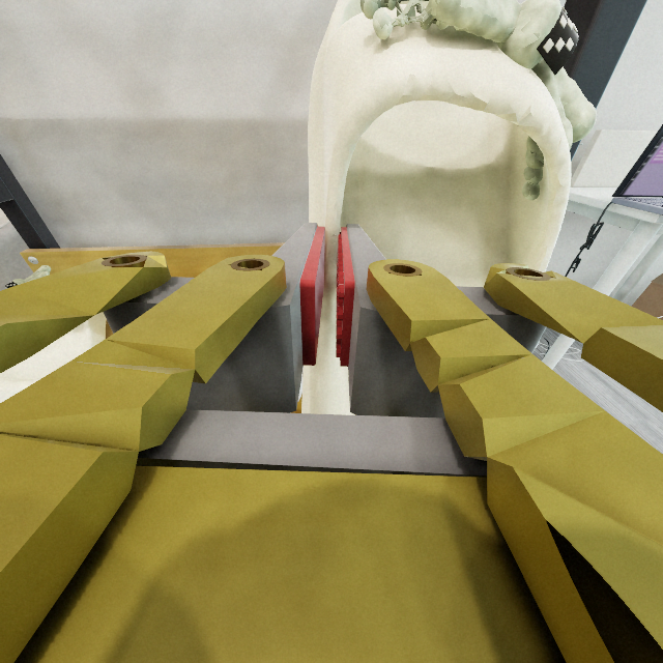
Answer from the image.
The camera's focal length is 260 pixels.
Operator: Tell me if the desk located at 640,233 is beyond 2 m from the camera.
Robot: no
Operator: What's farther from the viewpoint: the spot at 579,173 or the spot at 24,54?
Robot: the spot at 579,173
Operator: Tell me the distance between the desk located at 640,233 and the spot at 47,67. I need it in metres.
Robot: 1.371 m
